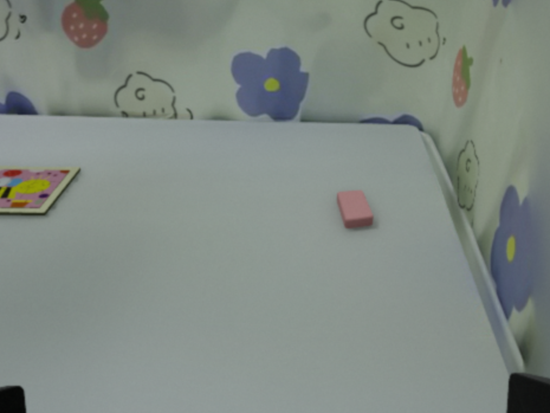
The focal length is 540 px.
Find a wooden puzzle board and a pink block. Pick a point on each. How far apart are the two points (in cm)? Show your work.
Wooden puzzle board: at (56, 195), depth: about 61.5 cm
Pink block: at (350, 214), depth: about 57.8 cm
Offset in the image plane: about 33.1 cm
Depth offset = 61.5 - 57.8 = 3.7 cm
Total distance = sqrt(offset in the image plane^2 + depth offset^2) = sqrt(33.1^2 + 3.7^2) = 33.3 cm
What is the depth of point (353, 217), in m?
0.574
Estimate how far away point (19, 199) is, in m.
0.606
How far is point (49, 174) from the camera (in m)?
0.657
